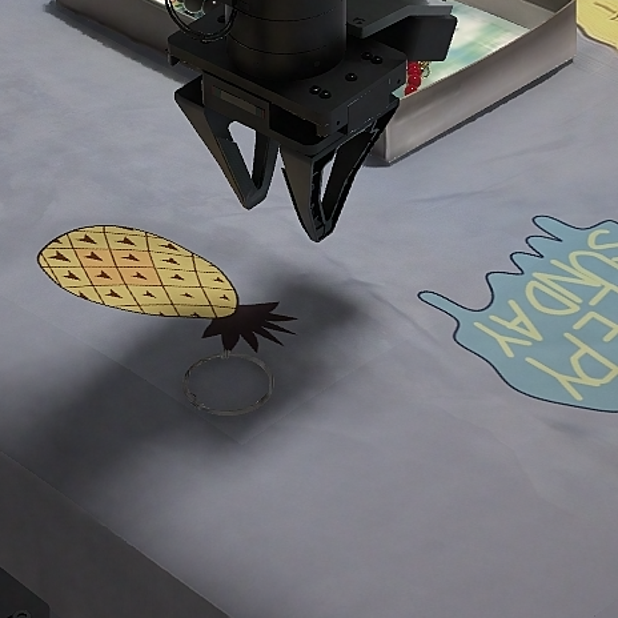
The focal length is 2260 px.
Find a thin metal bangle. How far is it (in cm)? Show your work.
Pixel: (263, 365)
Edge pixels: (182, 382), (274, 382)
Span in pixels = 274 - 182 = 92 px
Physical span: about 4.6 cm
Depth = focal length * physical span / span in pixels = 2260 * 4.6 / 92 = 113.0 cm
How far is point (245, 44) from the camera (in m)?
1.056
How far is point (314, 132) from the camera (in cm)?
106.0
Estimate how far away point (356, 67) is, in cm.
106.7
